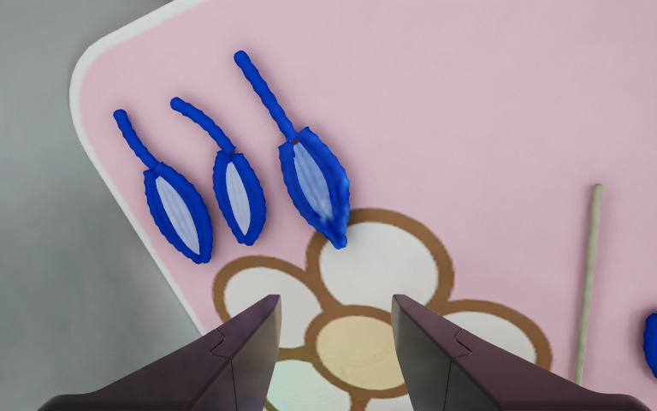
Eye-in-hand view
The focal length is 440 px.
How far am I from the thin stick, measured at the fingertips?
about 11.0 cm
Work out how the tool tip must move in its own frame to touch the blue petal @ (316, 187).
0.8 cm to the left / 1.8 cm up / 6.1 cm forward
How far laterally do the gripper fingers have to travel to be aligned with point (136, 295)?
11.5 cm to the left
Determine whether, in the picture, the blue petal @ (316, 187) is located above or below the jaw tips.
above
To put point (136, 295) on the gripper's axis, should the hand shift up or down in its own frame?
down
